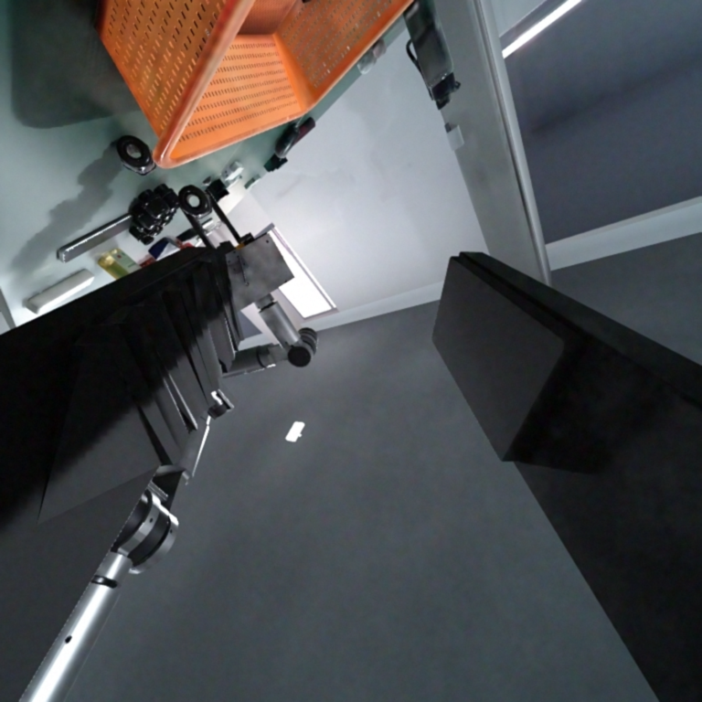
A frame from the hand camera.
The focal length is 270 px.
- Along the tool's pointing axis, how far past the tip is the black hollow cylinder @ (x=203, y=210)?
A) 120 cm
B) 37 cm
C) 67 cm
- B
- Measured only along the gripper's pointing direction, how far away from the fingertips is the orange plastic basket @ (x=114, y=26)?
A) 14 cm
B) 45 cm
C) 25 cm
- C
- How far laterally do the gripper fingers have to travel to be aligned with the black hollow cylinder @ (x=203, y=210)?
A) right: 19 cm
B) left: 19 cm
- B
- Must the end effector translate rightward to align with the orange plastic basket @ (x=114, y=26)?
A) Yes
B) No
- B
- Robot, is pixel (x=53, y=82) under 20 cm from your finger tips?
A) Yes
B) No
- B
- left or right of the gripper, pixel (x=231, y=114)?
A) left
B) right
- A
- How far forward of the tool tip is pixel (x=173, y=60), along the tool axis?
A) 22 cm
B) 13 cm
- A
